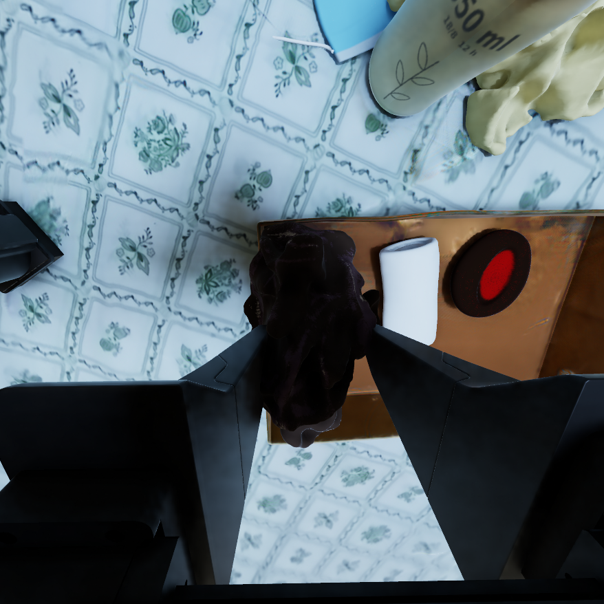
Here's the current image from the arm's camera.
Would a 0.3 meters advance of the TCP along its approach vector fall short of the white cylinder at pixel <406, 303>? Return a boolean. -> False
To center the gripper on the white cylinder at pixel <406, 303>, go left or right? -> Right.
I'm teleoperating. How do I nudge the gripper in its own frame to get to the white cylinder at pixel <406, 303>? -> 0.107 meters right, 0.039 meters down, 0.136 meters forward.
